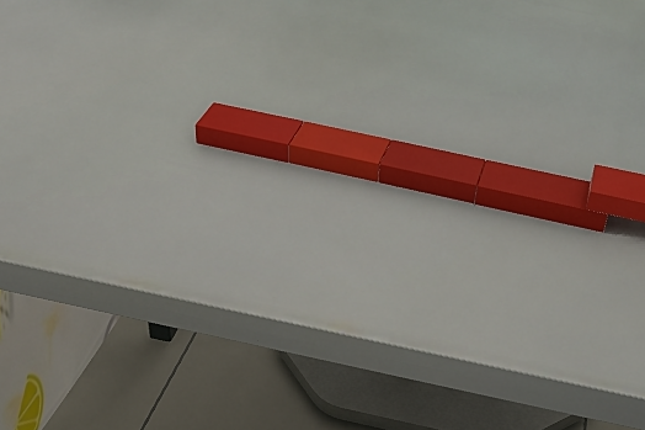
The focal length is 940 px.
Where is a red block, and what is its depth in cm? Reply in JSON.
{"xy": [318, 141], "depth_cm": 55.1}
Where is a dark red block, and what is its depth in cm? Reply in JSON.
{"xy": [444, 176], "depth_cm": 53.3}
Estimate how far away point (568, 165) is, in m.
0.576
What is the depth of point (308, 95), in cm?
61.7
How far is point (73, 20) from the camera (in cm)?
67.3
